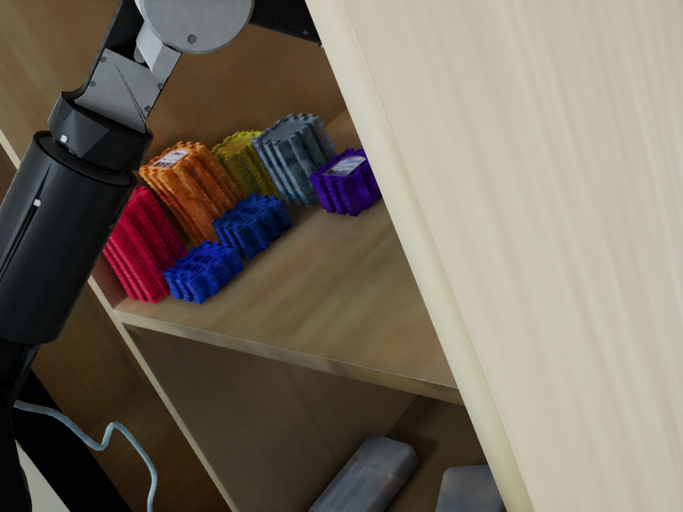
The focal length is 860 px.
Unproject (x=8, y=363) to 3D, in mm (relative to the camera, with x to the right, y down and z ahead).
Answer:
(-206, 66, 528)

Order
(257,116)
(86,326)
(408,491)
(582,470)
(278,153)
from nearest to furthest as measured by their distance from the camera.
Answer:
(582,470)
(278,153)
(257,116)
(408,491)
(86,326)

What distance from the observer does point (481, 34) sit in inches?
10.71

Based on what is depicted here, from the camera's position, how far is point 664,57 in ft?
1.207

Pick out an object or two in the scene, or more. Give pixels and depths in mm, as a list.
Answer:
- large power bank [362,489]: 923 mm
- purple ridged block [364,203]: 712 mm
- bright blue ridged block [238,267]: 706 mm
- dark blue ridged block [255,245]: 723 mm

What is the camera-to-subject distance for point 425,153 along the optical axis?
0.257m

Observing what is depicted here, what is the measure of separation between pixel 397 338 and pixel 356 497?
0.422m

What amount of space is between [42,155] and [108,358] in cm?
157.4

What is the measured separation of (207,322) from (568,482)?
37.9 cm

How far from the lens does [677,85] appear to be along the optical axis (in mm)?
380

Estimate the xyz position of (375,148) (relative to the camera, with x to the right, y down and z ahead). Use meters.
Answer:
(0.010, -0.032, 0.254)

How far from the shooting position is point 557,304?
32.1cm

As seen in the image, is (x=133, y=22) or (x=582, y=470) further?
(x=133, y=22)

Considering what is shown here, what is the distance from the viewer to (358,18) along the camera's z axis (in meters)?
0.231

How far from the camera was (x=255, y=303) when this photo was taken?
2.153ft

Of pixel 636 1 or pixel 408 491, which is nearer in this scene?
pixel 636 1

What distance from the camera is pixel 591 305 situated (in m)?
0.340

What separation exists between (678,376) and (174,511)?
1352mm
